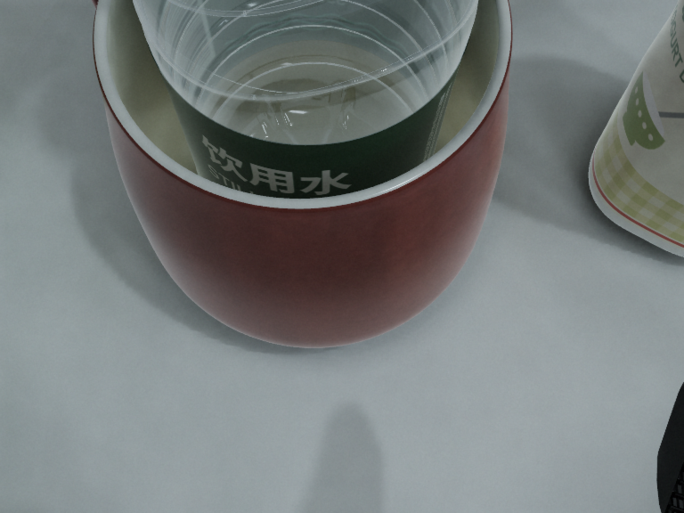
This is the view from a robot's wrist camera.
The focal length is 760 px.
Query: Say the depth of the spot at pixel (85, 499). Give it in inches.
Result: It's roughly 7.8 in from the lens.
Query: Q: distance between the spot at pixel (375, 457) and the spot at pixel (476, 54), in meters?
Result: Approximately 0.105 m.
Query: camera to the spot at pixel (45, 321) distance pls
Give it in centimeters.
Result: Depth: 21.5 cm.
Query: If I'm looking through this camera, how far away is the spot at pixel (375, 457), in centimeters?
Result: Roughly 20.2 cm.
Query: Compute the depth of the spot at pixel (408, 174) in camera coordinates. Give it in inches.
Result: It's about 5.2 in away.
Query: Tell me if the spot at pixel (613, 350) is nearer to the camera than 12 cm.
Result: no
